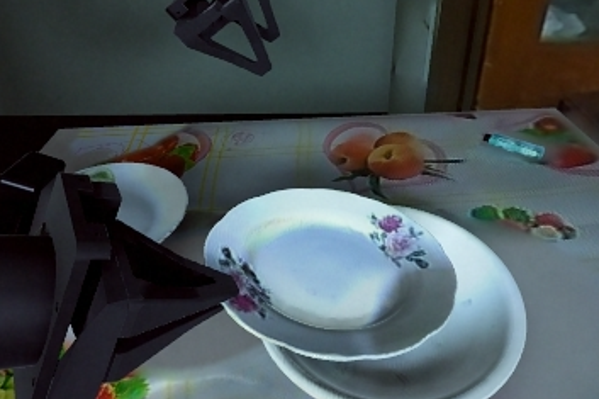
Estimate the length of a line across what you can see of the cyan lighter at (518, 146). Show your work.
True size: about 7.5 cm
Opposite edges: (483, 136), (542, 153)
Size in the image = sqrt((542 - 483)^2 + (153 - 136)^2) = 61 px
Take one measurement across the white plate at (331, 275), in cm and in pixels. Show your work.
True size: about 15.8 cm
Opposite edges: (204, 251), (454, 297)
Size in the image = sqrt((454 - 204)^2 + (297 - 251)^2) = 254 px
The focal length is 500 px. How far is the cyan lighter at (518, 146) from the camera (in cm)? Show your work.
Distance = focal length * true size / size in the image = 500 * 7.5 / 61 = 61.5 cm
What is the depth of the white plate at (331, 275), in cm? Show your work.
Distance = focal length * true size / size in the image = 500 * 15.8 / 254 = 31.1 cm
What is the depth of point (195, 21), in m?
0.433
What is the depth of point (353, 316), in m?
0.304
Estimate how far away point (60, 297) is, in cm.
20.4
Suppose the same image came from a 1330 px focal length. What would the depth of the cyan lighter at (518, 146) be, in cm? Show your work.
Distance = focal length * true size / size in the image = 1330 * 7.5 / 61 = 163.5 cm
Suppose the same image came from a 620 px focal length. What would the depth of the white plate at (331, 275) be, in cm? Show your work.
Distance = focal length * true size / size in the image = 620 * 15.8 / 254 = 38.6 cm
